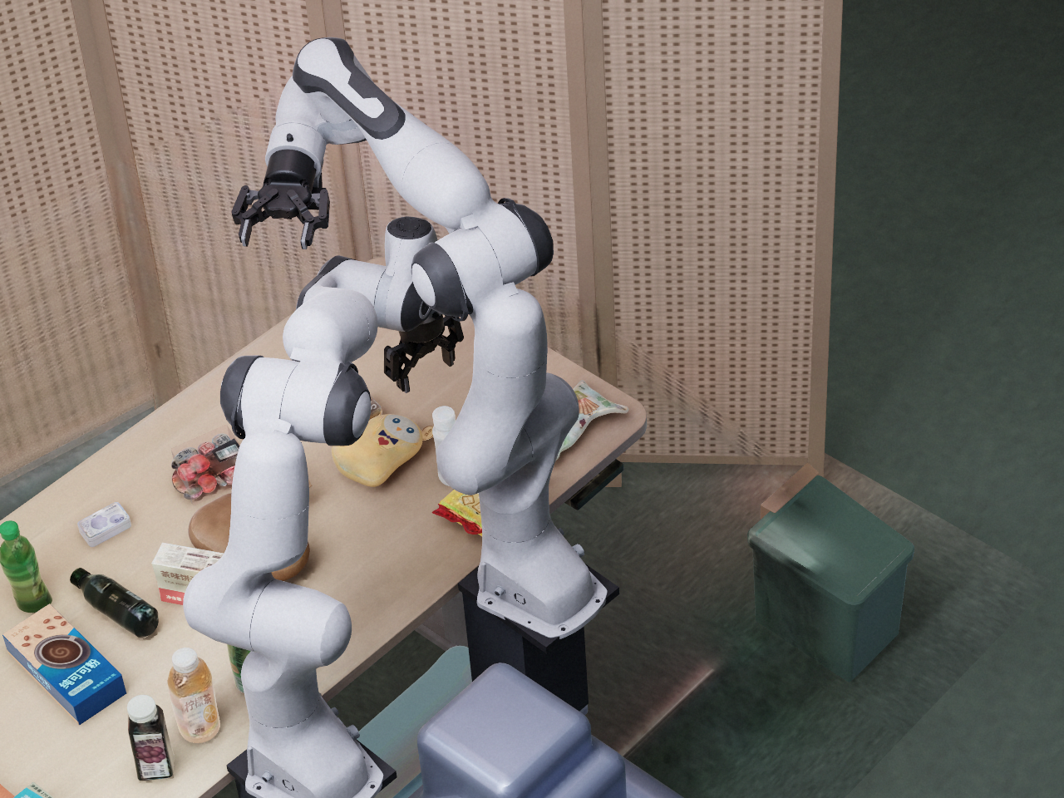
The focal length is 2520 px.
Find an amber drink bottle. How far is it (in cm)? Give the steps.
Pixel: (197, 687)
Opposite edges: (172, 704), (215, 697)
Span in pixels = sqrt((215 - 172)^2 + (704 - 697)^2) = 44 px
Physical span: about 6.7 cm
Depth = focal length * physical span / span in pixels = 2520 * 6.7 / 44 = 383.7 cm
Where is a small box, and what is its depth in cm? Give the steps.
Pixel: (97, 525)
Opposite edges: (82, 536), (126, 512)
Span in pixels = sqrt((126 - 82)^2 + (536 - 512)^2) = 50 px
Physical span: about 8.3 cm
Depth = focal length * physical span / span in pixels = 2520 * 8.3 / 50 = 418.3 cm
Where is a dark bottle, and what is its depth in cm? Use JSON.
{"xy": [139, 610], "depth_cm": 407.2}
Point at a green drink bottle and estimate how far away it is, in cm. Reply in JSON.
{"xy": [29, 575], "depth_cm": 408.8}
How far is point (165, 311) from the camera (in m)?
5.292
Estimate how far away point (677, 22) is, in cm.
447.0
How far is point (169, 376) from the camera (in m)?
5.429
